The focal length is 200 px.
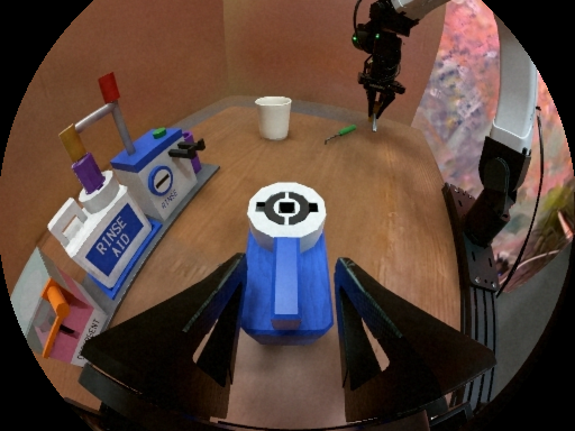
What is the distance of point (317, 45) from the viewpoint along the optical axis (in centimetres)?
47.1

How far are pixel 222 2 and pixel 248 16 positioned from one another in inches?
5.47

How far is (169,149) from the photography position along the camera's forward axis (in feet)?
0.730

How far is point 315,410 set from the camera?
0.375 feet

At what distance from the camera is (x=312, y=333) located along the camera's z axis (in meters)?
0.101

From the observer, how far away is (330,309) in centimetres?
10.9

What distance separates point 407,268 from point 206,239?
0.255 metres

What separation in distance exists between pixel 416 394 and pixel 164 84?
0.693 metres

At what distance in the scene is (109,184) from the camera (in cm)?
15.4

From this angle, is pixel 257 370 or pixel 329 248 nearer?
pixel 257 370

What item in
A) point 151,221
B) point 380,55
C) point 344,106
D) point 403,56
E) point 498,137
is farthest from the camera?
point 344,106

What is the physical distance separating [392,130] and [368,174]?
28.7 centimetres

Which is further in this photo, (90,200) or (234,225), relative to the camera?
(234,225)

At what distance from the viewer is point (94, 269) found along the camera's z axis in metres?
0.142

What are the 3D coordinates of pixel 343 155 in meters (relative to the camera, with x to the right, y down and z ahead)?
(0.111, -0.120, 0.375)

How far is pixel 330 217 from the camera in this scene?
10.45 inches

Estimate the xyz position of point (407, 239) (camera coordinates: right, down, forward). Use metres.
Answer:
(0.164, 0.033, 0.239)
